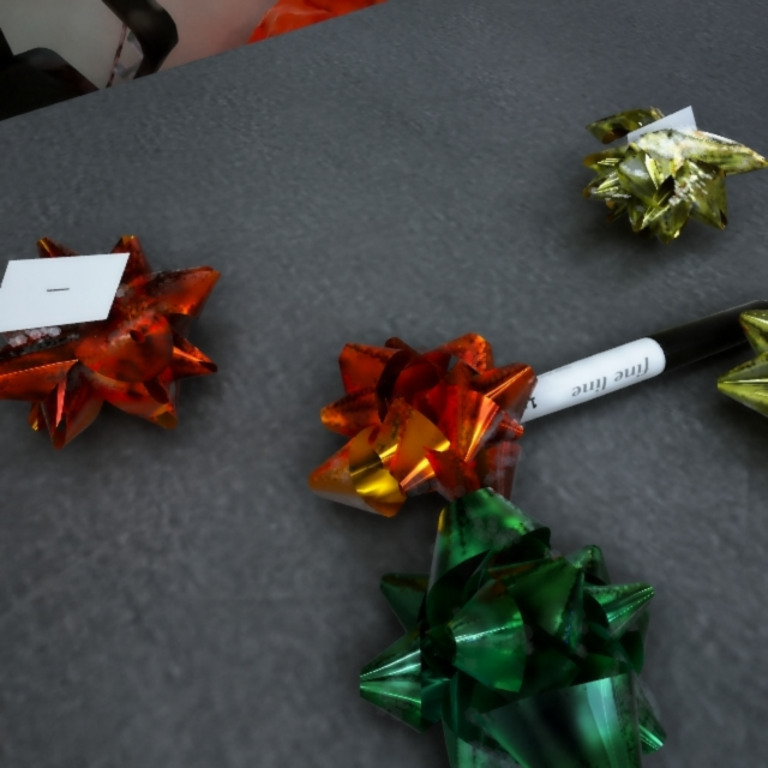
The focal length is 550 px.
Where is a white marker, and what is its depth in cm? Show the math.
Position in the image: (582, 385)
Endpoints: (583, 358), (597, 397)
Span in the image = √((597 − 583)² + (397 − 358)²) = 41 px
True span ≈ 1.2 cm
Distance = focal length × true span / span in the image = 550 × 1.2 / 41 = 16.1 cm
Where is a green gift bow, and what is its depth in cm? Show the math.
Position in the image: (552, 665)
Endpoints: (403, 627), (649, 627)
Span in the image = 649 − 403 = 246 px
True span ≈ 5.1 cm
Distance = focal length × true span / span in the image = 550 × 5.1 / 246 = 11.4 cm
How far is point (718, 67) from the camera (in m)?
0.276
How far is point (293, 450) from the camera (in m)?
0.155
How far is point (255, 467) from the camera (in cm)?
15.3
